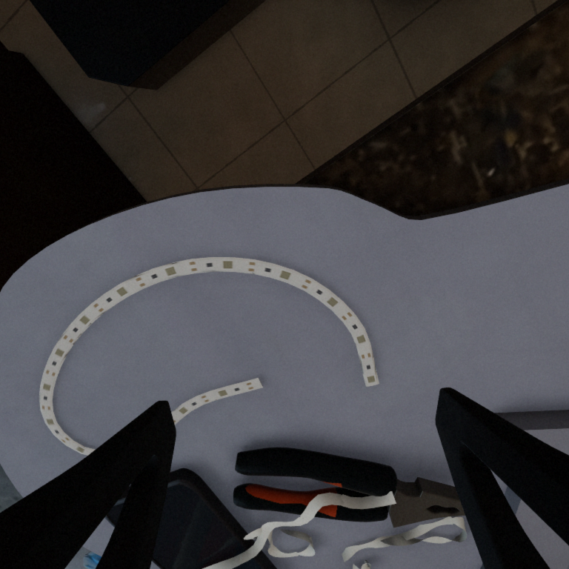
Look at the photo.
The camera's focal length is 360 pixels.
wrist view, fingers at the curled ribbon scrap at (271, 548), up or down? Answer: down
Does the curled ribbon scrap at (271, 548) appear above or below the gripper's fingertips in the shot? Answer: below
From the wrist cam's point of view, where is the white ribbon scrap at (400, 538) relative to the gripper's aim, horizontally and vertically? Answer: right: 8.6 centimetres / down: 21.7 centimetres
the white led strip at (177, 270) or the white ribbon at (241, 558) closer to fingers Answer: the white led strip
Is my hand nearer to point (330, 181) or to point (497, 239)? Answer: point (330, 181)
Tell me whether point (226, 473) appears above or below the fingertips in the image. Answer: below
